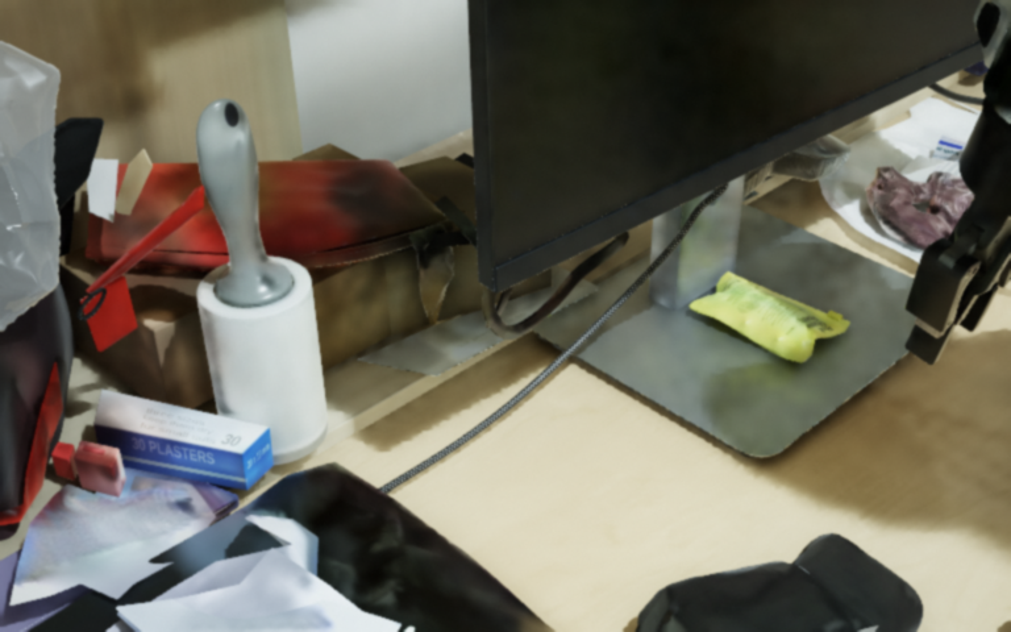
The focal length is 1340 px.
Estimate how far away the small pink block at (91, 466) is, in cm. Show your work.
Actual span: about 4.7 cm
Endpoints: (51, 456), (124, 474)
Span in the image = sqrt((124 - 51)^2 + (474 - 456)^2) = 75 px
Depth = focal length * actual span / span in the image = 1340 * 4.7 / 75 = 84.0 cm
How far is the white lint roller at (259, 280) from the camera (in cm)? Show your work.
Actual span: about 6.5 cm
Endpoints: (197, 288), (309, 274)
Span in the image = sqrt((309 - 197)^2 + (288 - 274)^2) = 113 px
Depth = focal length * actual span / span in the image = 1340 * 6.5 / 113 = 77.1 cm
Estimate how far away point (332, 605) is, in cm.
62.4
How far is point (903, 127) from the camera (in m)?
1.209
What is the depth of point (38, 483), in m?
0.796
